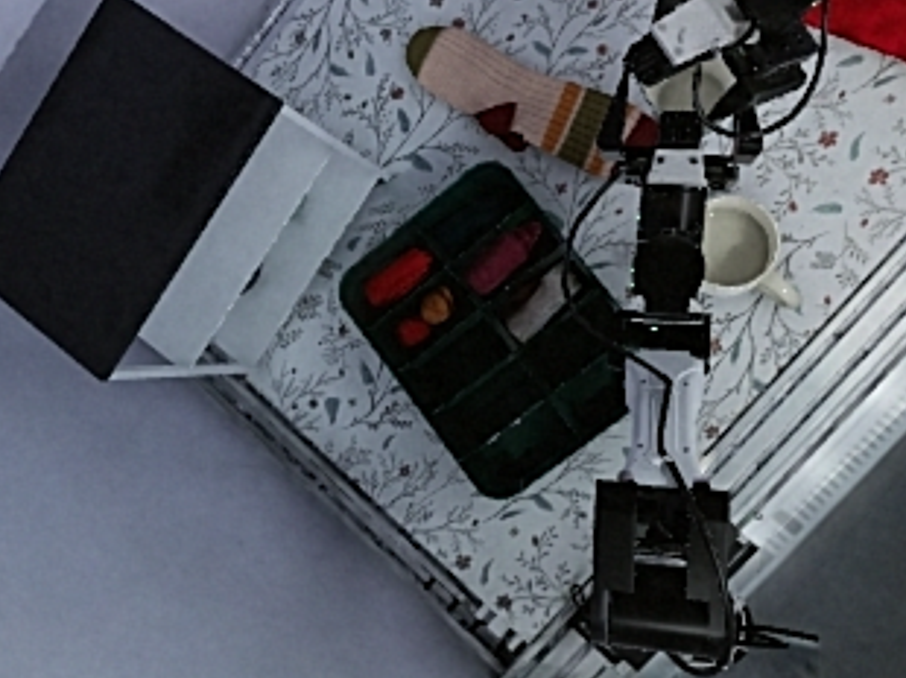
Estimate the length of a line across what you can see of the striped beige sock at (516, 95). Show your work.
Actual size ≈ 8.9 cm
Edges: (498, 137), (529, 67)
Apparent size = √((529 − 498)² + (137 − 67)²) = 77 px
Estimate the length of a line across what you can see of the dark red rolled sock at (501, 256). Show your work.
Actual size ≈ 9.8 cm
Edges: (472, 286), (536, 222)
Apparent size = √((536 − 472)² + (286 − 222)²) = 91 px
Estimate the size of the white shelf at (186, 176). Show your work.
Actual size ≈ 29.3 cm
Edges: (67, 356), (251, 80)
Apparent size = √((251 − 67)² + (356 − 80)²) = 332 px
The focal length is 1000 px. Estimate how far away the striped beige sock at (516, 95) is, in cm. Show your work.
Distance = focal length × actual size ÷ apparent size = 1000 × 8.9 ÷ 77 = 115.6 cm
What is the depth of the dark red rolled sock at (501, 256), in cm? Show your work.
Distance = focal length × actual size ÷ apparent size = 1000 × 9.8 ÷ 91 = 107.7 cm
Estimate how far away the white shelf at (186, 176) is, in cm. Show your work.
Distance = focal length × actual size ÷ apparent size = 1000 × 29.3 ÷ 332 = 88.3 cm
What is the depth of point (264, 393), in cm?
123.2
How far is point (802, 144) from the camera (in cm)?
105.6
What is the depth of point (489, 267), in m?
1.089
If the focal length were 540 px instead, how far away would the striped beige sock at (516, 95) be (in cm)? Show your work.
Distance = focal length × actual size ÷ apparent size = 540 × 8.9 ÷ 77 = 62.4 cm
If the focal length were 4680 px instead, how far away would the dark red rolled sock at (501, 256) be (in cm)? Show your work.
Distance = focal length × actual size ÷ apparent size = 4680 × 9.8 ÷ 91 = 504.0 cm
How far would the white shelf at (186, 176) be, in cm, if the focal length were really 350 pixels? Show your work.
Distance = focal length × actual size ÷ apparent size = 350 × 29.3 ÷ 332 = 30.9 cm
